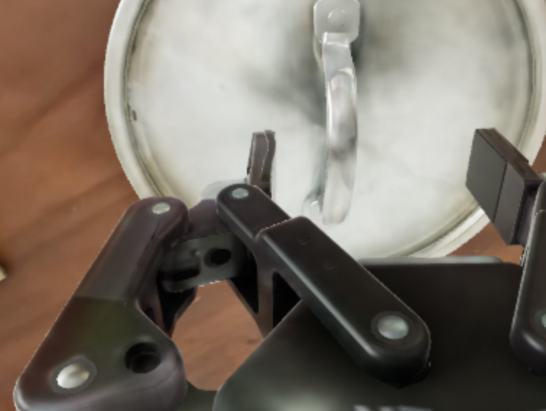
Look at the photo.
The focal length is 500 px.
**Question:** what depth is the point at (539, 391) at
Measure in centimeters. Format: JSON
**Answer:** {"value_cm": 7.5}

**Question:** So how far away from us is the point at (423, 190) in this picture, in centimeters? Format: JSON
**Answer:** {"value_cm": 22.9}

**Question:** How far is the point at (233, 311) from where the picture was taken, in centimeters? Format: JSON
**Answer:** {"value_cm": 32.1}

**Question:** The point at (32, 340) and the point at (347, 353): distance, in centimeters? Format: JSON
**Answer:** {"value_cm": 31.0}

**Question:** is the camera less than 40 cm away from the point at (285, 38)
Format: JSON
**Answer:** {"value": true}

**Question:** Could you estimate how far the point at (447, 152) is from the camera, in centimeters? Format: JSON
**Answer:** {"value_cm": 21.8}

